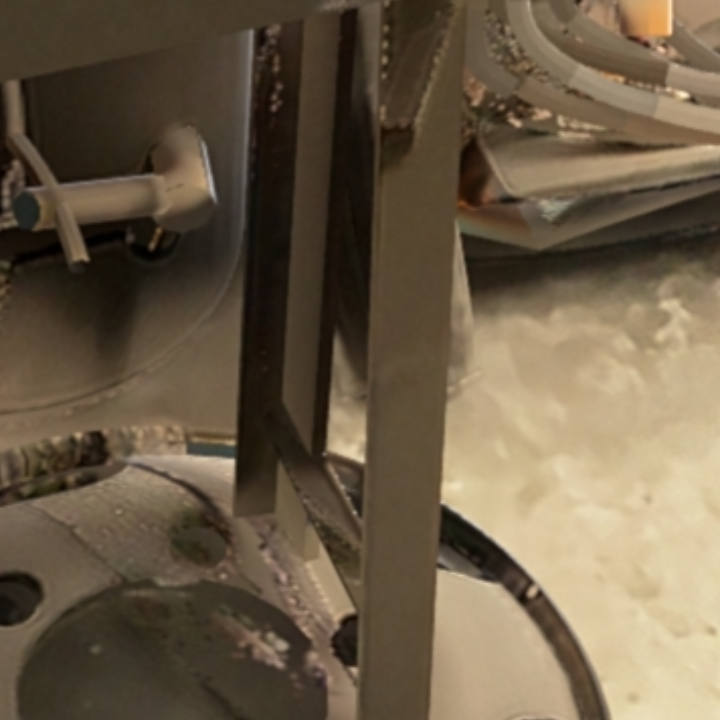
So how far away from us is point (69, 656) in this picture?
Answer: 2.33m
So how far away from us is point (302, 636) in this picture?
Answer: 2.35m
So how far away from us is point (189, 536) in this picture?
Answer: 2.40m
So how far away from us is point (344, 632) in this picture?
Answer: 2.35m
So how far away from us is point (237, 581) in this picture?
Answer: 2.35m
